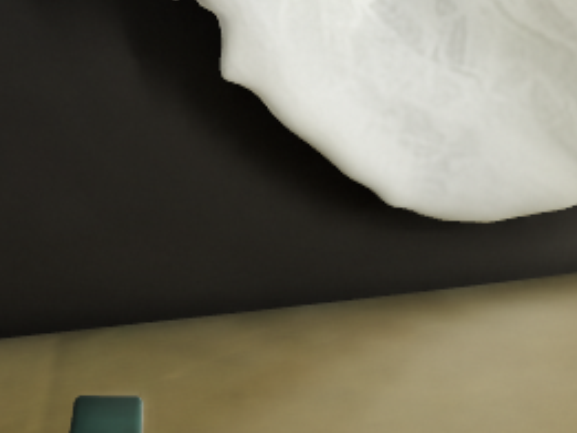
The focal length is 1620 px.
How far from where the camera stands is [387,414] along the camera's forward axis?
37.6 centimetres

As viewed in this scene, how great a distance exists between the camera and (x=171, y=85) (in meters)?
0.501

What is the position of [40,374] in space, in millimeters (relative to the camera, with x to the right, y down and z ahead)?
(-69, 44, 451)

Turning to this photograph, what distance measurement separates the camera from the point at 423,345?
436mm

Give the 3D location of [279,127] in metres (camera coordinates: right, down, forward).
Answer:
(-0.003, -0.028, 0.506)

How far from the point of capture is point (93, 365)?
0.455m

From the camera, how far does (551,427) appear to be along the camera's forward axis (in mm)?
352

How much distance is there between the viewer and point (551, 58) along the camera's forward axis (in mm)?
479

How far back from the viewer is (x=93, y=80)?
498 millimetres

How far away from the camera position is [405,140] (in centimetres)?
47.6

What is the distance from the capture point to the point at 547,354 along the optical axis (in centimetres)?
41.3

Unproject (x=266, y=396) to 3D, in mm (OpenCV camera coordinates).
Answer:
(-6, 45, 402)

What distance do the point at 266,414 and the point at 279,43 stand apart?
0.118 metres

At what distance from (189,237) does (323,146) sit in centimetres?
6.3
